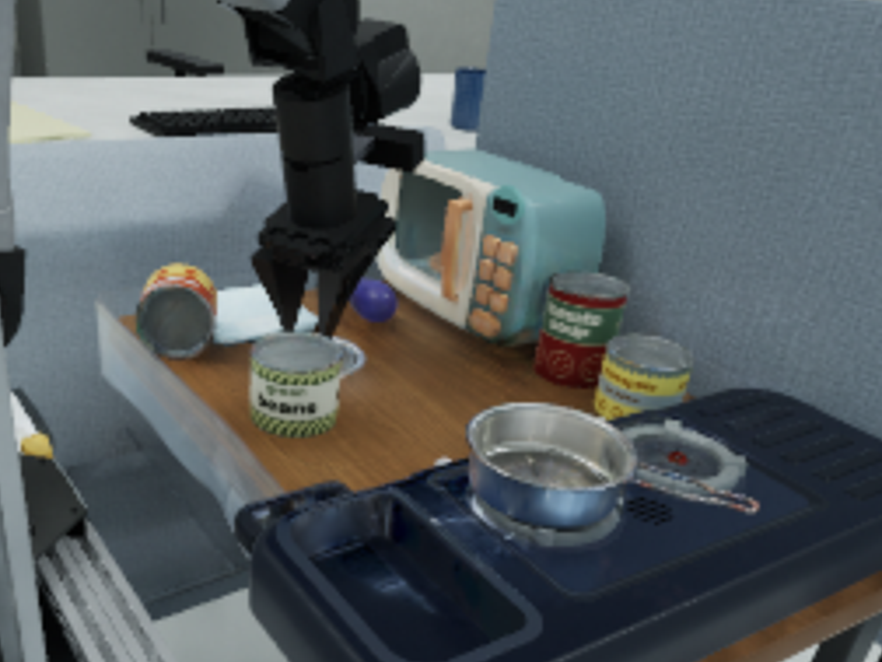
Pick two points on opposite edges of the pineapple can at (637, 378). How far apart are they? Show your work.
Physical size ≈ 6.7 cm
Endpoints: (599, 378), (689, 378)
Size in pixels = 689 − 599 = 90 px
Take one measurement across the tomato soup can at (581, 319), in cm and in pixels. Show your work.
Physical size ≈ 10.4 cm
Endpoints: (565, 385), (593, 273)
Size in pixels = √((593 − 565)² + (385 − 273)²) = 115 px
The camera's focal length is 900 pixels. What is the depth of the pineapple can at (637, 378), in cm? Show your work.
Distance = focal length × physical size ÷ size in pixels = 900 × 6.7 ÷ 90 = 67.0 cm
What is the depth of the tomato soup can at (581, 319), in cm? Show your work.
Distance = focal length × physical size ÷ size in pixels = 900 × 10.4 ÷ 115 = 81.4 cm
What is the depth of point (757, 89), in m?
0.681
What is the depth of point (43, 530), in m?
0.521
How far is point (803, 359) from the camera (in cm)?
69.7
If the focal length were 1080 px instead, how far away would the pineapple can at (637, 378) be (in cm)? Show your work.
Distance = focal length × physical size ÷ size in pixels = 1080 × 6.7 ÷ 90 = 80.4 cm
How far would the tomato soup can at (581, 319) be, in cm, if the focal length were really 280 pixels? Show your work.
Distance = focal length × physical size ÷ size in pixels = 280 × 10.4 ÷ 115 = 25.3 cm
